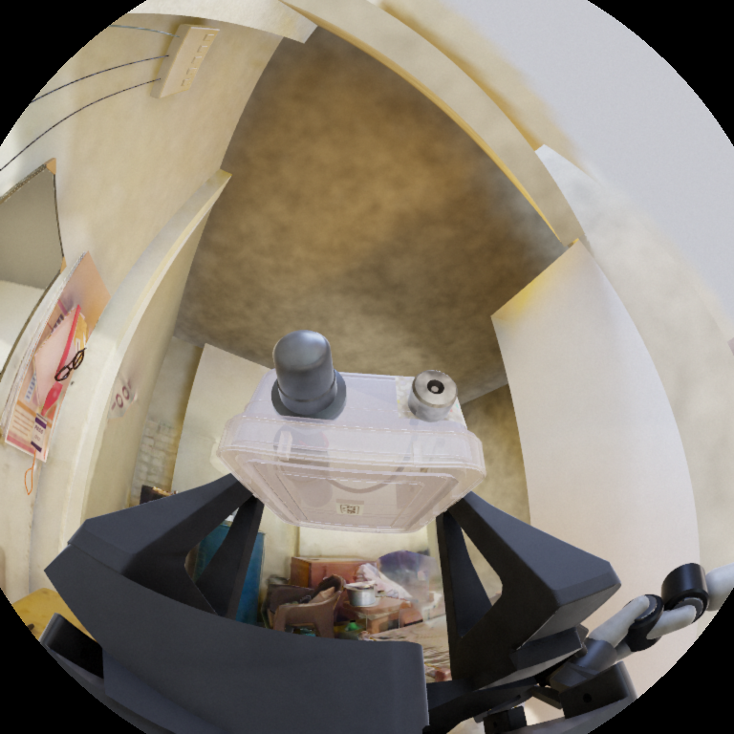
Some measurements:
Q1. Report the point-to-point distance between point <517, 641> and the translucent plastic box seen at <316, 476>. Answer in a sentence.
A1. The distance separating point <517, 641> and the translucent plastic box seen at <316, 476> is roughly 65 millimetres.

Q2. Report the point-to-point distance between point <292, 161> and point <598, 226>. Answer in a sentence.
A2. The distance separating point <292, 161> and point <598, 226> is roughly 1702 millimetres.

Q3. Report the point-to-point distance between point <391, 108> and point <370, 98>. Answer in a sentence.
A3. The distance separating point <391, 108> and point <370, 98> is roughly 131 millimetres.

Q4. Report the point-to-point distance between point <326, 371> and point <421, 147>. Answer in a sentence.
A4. The distance separating point <326, 371> and point <421, 147> is roughly 1894 millimetres.

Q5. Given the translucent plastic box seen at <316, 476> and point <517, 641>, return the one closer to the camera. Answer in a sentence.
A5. Depth-wise, of the translucent plastic box seen at <316, 476> and point <517, 641>, the nearer is point <517, 641>.

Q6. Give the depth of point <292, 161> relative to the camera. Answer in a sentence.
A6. The depth of point <292, 161> is 1484 millimetres.

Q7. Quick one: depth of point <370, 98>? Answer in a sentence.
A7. The depth of point <370, 98> is 1148 millimetres.

